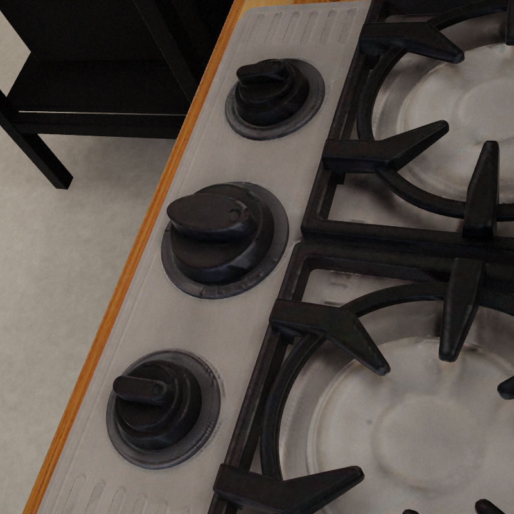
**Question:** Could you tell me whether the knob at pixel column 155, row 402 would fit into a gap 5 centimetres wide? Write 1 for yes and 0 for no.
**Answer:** 1

